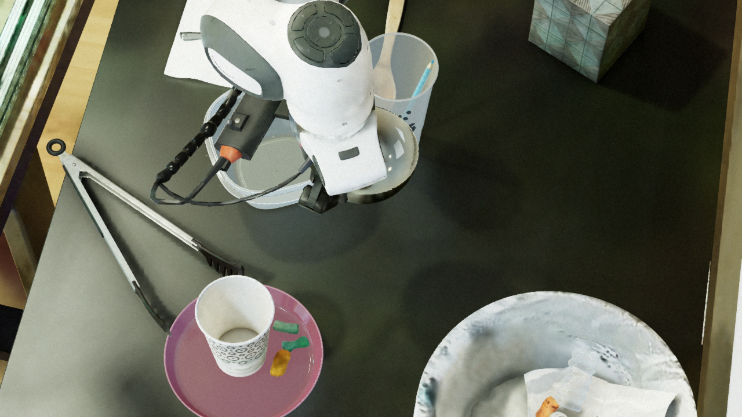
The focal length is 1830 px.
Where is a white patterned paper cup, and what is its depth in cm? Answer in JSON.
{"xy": [242, 319], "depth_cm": 213.2}
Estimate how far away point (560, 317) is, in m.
1.88
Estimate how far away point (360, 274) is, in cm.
219.7
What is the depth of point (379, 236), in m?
2.22
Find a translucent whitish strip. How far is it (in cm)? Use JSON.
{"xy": [582, 356], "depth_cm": 187.2}
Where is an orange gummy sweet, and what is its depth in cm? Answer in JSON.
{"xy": [283, 360], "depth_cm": 213.0}
